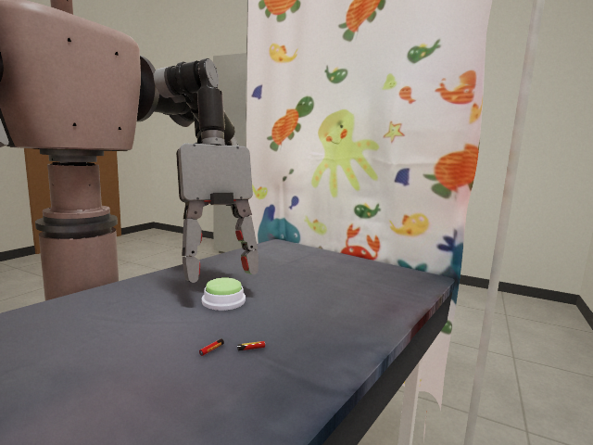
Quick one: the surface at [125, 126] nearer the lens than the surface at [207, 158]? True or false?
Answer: False.
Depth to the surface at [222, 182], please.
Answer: Its depth is about 73.1 centimetres.
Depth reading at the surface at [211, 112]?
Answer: I'd estimate 72.4 centimetres.
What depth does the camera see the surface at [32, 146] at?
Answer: 69.7 centimetres or so.
